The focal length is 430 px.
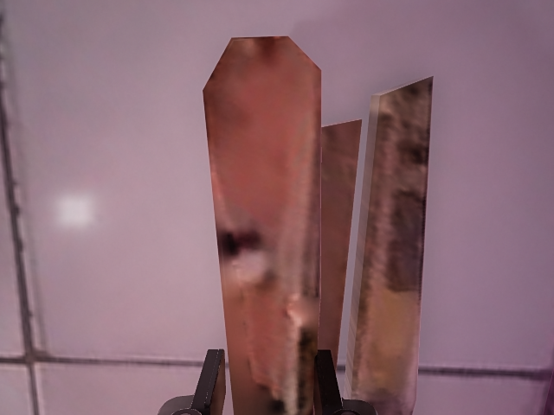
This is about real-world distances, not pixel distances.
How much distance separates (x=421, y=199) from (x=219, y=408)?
0.12 m

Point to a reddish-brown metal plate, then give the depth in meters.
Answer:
(278,343), 0.169 meters

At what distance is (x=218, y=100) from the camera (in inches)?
5.74

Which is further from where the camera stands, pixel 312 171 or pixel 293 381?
pixel 293 381

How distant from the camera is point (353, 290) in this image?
0.21 metres

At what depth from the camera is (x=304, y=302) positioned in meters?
0.17

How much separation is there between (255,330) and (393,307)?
6.8cm

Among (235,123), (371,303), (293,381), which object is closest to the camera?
(235,123)

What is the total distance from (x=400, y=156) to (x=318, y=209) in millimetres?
49

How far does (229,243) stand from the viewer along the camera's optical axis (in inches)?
6.24

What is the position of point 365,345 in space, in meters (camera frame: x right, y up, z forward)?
(0.042, -0.065, 0.201)

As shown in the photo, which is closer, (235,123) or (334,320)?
(235,123)

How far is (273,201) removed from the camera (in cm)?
15.5

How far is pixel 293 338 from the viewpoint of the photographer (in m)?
0.17

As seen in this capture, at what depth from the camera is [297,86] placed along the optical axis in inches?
5.71

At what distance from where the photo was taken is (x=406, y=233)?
0.615 feet

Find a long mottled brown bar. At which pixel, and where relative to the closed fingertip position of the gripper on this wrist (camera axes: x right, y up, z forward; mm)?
(386,161), offset (49, 87, -1)

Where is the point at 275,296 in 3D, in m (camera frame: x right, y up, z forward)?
(-0.001, -0.034, 0.164)

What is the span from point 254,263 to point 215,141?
0.155 ft
